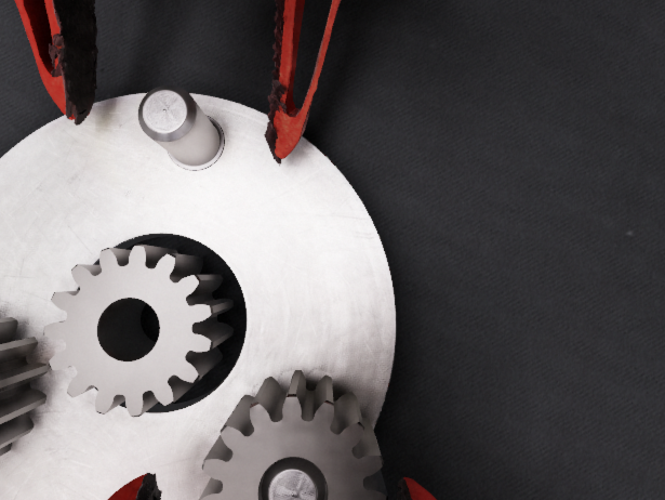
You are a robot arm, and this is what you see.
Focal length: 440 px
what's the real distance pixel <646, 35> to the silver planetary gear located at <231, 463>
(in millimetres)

177

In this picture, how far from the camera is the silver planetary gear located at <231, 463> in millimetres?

100

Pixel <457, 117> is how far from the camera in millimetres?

139

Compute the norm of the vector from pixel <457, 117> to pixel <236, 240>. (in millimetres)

80

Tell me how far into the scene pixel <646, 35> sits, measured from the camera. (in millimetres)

142

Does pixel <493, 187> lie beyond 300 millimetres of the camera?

No

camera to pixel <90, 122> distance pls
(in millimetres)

129

